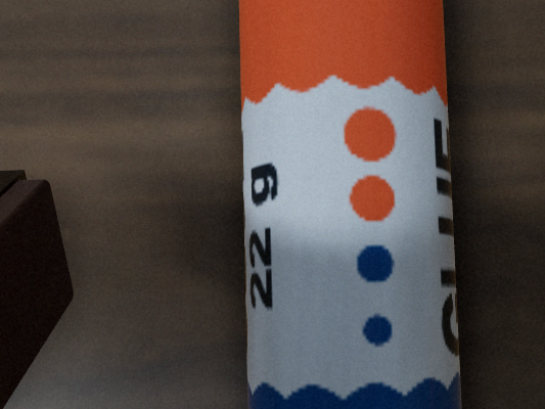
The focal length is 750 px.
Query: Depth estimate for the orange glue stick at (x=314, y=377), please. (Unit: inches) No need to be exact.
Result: 3 inches.
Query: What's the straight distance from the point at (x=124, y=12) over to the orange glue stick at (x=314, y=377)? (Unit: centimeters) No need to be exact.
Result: 7 centimeters.
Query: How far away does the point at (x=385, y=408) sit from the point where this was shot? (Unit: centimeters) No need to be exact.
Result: 8 centimeters.
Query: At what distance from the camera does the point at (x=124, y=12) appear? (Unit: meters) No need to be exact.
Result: 0.12 meters.
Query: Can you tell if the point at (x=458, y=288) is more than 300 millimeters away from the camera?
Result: No.
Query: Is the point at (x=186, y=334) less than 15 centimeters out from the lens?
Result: Yes.
